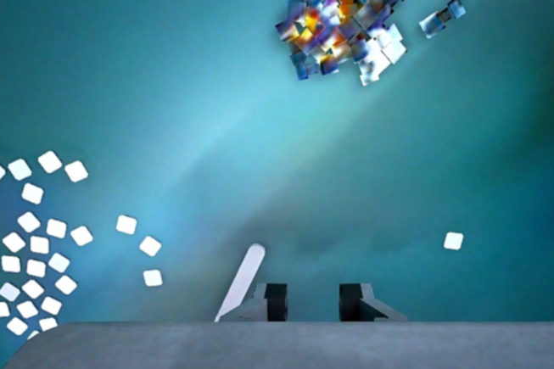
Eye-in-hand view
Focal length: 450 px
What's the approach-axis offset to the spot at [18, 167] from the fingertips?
0.03 meters
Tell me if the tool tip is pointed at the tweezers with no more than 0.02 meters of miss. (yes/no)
no
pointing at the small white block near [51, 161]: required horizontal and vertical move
left: 0.13 meters, up: 0.06 meters
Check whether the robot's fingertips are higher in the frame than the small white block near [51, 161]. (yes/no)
no
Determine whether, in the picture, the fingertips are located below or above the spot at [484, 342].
above
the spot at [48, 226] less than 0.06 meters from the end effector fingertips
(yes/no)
no
